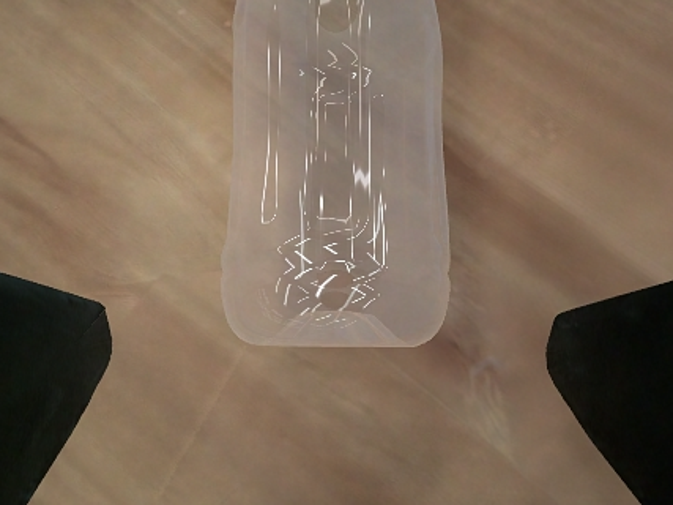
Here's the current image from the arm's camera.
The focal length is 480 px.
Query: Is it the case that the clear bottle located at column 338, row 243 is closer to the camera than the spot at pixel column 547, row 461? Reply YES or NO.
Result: YES.
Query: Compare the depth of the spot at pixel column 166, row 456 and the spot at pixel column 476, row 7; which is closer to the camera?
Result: The spot at pixel column 166, row 456.
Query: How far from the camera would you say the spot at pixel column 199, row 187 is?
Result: Around 0.169 m.
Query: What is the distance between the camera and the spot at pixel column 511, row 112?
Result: Around 0.174 m.
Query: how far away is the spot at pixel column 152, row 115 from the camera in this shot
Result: Around 0.174 m.
